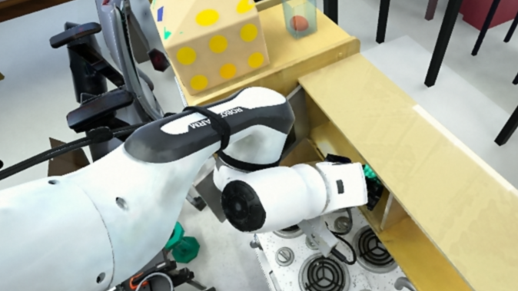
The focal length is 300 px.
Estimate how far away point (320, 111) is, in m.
0.75
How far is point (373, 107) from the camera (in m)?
0.57
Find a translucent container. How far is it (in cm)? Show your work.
Pixel: (303, 21)
Opposite edges: (284, 16), (316, 11)
Apparent span = √((316 - 284)² + (16 - 11)²) = 32 px
True span ≈ 7.3 cm
Distance from the camera = focal length · true span / apparent span = 300 · 7.3 / 32 = 68.4 cm
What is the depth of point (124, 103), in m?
1.02
